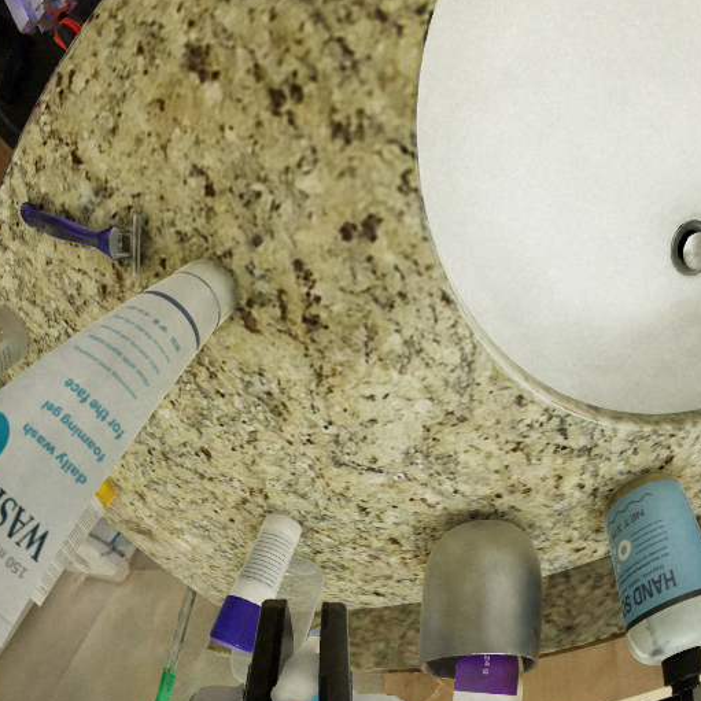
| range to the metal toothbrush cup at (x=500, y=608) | 191 mm. |
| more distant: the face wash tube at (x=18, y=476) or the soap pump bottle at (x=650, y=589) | The soap pump bottle. |
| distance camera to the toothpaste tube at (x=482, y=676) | 162 mm. |
